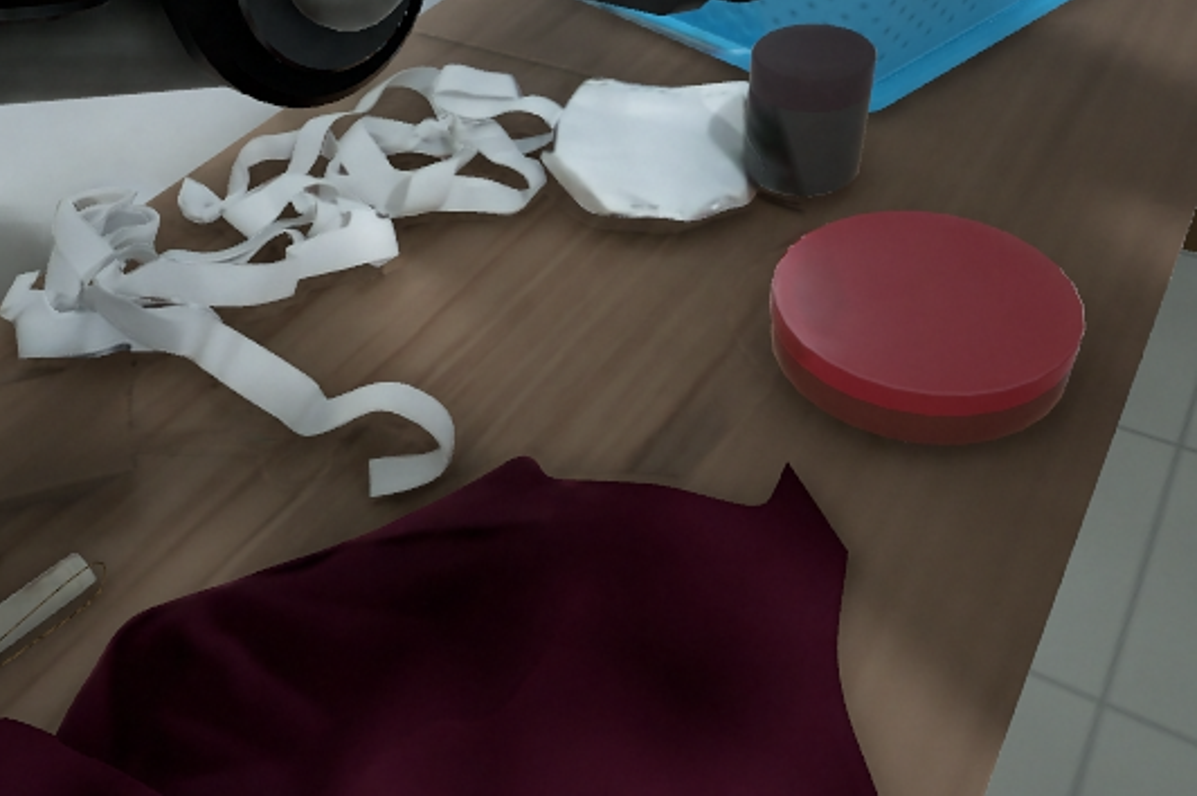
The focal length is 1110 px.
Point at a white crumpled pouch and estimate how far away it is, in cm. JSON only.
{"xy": [613, 165], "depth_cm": 51.1}
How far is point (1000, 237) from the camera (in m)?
0.44
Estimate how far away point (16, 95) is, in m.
0.19
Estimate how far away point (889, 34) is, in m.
0.56
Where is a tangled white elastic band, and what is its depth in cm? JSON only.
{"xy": [48, 318], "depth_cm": 47.5}
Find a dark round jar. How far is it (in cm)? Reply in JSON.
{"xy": [820, 138], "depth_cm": 49.2}
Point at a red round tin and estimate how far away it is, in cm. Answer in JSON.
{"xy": [961, 428], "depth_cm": 38.5}
